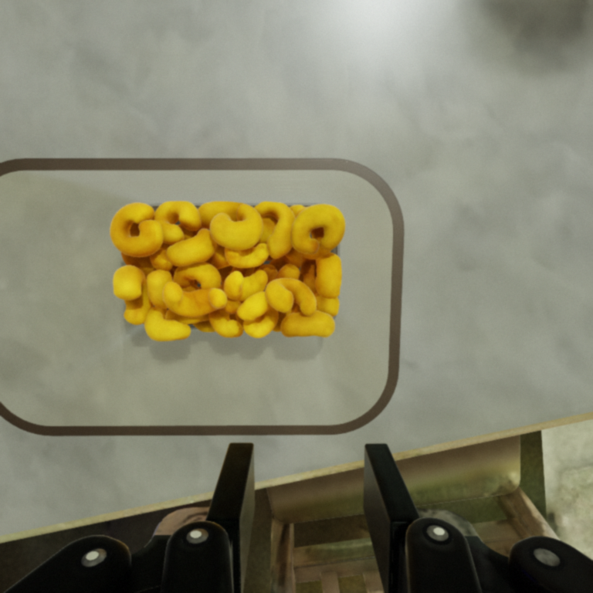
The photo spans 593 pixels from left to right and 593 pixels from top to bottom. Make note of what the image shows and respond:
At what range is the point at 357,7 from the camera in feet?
0.908

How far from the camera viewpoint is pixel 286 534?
65.6 cm

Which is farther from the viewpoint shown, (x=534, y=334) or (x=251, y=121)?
(x=534, y=334)

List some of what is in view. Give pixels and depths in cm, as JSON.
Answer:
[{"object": "puff", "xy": [214, 296], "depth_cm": 25.1}]

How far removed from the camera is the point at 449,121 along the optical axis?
0.288 m

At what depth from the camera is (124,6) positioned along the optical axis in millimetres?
276

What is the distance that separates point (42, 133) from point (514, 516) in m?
0.772

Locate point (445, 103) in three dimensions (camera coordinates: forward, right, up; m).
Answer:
(0.286, 0.101, 0.132)

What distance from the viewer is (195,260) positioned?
25.7 centimetres

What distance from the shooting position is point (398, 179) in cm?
29.4

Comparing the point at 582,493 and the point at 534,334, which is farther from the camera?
the point at 582,493

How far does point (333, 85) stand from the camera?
11.19 inches

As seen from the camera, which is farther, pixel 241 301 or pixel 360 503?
pixel 360 503

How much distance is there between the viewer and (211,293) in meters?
0.252

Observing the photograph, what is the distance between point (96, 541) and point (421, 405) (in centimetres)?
27.7

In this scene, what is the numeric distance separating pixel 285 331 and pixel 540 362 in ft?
0.651

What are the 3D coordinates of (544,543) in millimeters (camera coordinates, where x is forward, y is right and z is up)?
(81, 48, -48)

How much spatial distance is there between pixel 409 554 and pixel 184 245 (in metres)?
0.210
